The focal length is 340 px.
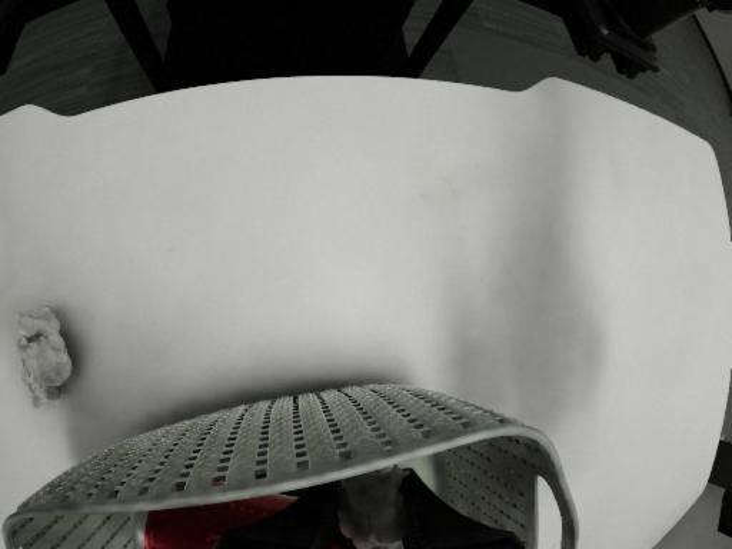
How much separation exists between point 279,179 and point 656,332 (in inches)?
13.34

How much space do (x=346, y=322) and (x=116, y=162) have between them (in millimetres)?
154

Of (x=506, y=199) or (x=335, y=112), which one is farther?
(x=506, y=199)

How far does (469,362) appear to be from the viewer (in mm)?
183

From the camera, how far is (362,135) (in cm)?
17.4

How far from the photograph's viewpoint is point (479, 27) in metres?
1.08

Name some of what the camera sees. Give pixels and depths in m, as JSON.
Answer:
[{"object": "white waste paper", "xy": [52, 362], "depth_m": 0.114}]

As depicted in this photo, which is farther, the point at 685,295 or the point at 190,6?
the point at 190,6

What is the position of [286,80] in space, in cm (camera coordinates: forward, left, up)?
(16.5, 4.4, 10.8)

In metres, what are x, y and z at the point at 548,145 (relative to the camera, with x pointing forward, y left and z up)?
(0.205, -0.129, 0.092)

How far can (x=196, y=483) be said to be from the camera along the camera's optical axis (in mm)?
67

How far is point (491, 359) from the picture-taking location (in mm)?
187

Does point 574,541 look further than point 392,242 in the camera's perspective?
No

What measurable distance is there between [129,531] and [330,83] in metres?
0.28

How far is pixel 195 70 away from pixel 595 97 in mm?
668

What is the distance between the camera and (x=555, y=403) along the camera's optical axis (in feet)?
0.65

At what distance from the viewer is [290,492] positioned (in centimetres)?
15.2

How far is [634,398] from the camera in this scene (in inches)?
8.76
